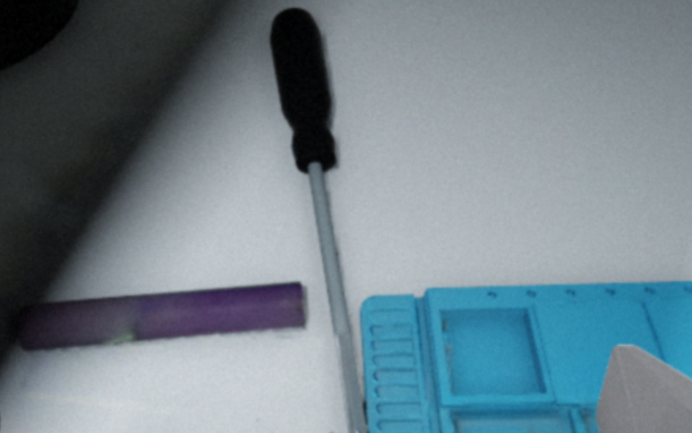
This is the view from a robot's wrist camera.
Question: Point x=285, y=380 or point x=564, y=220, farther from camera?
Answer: Point x=564, y=220.

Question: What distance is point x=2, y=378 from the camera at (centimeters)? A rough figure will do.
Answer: 29 cm.

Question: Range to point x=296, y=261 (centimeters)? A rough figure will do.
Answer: 32 cm.

